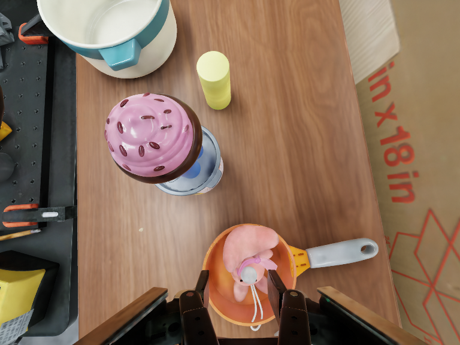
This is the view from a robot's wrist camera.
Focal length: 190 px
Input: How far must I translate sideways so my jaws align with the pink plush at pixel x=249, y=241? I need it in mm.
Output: right: 10 millimeters
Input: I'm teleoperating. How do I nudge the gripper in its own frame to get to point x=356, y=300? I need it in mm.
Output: right: 127 millimeters; down: 40 millimeters; forward: 50 millimeters
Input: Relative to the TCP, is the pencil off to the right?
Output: no
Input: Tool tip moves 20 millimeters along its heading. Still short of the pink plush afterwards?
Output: no
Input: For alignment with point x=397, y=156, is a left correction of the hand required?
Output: no
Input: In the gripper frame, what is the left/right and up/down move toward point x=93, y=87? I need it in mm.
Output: left: 177 millimeters; up: 203 millimeters
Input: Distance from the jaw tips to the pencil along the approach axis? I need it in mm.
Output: approx. 104 millimeters
